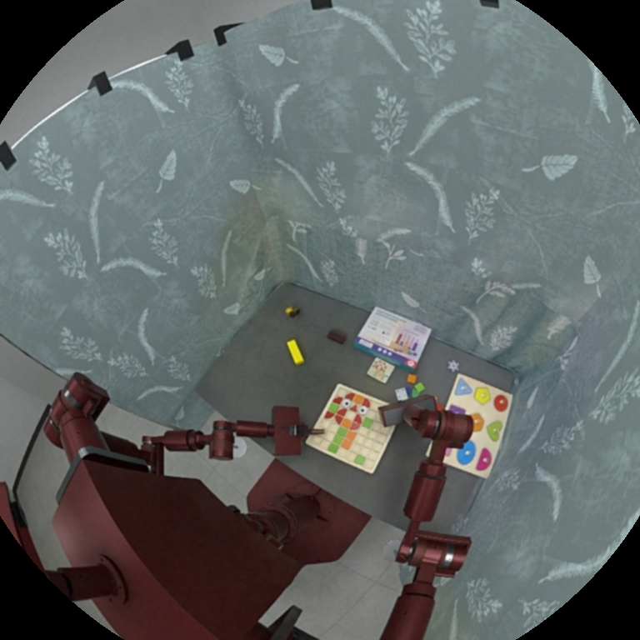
Query: distance camera the wooden mosaic board at (369, 438)
Answer in a sentence.
Result: The camera is 0.699 meters from the wooden mosaic board at (369, 438).
Query: Please report how much more distance separates the camera from the wooden shape peg board at (486, 412) than from the spot at (184, 555). Tell me briefly.
Result: Close to 0.473 meters.
Query: Next, the distance between the wooden mosaic board at (369, 438) and the wooden shape peg board at (486, 412). Tell me briefly.
Result: Just about 0.384 meters.
Query: How far does the spot at (466, 411) lie from the point of view of this shot? Tell me briefly.
Result: I'd estimate 0.681 meters.
Query: Estimate the distance between the camera and the spot at (445, 572). Tell me briefly.
Result: 0.282 meters from the camera.
Query: If I'm looking through this camera, how far away is the spot at (253, 584)? Tell me briefly.
Result: The spot at (253, 584) sits about 0.206 meters away.
Query: Judging by depth only, is the spot at (272, 473) nearer to the viewer than the spot at (200, 542)? (yes/no)
Result: no
